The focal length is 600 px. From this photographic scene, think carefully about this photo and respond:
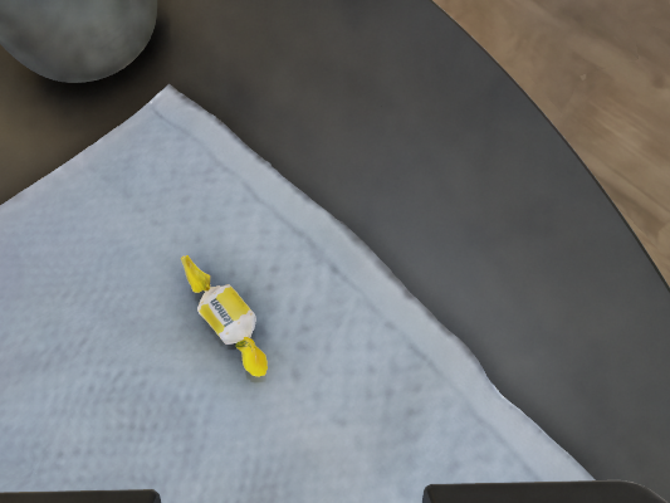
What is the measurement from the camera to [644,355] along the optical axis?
0.229 metres

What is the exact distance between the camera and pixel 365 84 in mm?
285

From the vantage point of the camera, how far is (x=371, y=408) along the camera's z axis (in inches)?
8.64

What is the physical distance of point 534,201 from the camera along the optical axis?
25.7 cm

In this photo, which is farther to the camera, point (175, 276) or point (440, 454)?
point (175, 276)

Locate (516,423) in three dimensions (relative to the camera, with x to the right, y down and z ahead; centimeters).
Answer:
(6.4, 6.1, 21.5)

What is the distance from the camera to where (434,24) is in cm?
30.0

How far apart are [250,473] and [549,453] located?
10.4cm

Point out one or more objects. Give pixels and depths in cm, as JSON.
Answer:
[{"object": "sweet", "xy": [226, 301], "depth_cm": 22.4}]

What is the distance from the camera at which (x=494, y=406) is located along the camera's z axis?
8.55 inches

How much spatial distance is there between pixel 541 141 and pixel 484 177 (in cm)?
3.2

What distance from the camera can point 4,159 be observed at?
271 mm

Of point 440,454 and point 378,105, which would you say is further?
point 378,105

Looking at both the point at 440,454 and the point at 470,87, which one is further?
the point at 470,87

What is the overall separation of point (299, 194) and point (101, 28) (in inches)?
4.36

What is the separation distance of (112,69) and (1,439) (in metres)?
0.169

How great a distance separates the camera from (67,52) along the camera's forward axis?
0.257 m

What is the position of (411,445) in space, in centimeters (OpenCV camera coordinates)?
(2.7, 6.8, 21.1)
